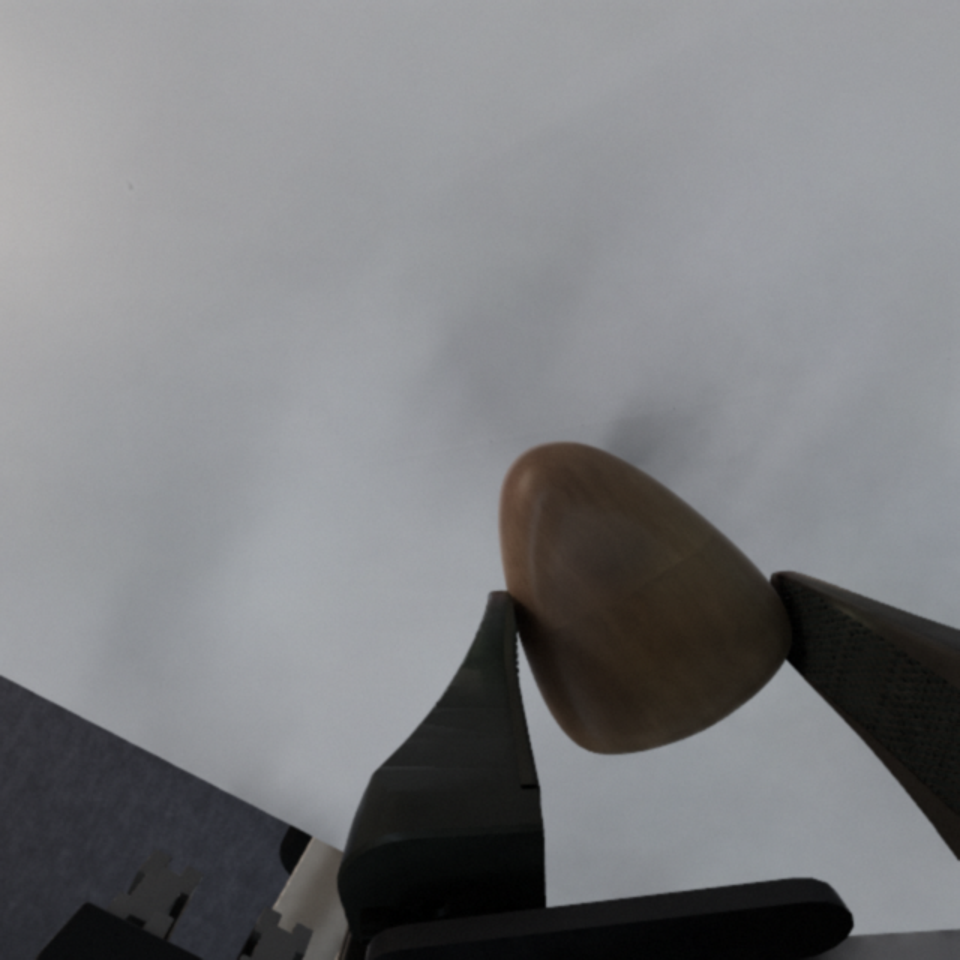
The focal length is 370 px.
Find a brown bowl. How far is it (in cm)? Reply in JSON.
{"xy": [666, 657], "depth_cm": 10.1}
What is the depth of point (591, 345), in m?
0.20
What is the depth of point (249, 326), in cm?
20.2
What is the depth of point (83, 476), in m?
0.21
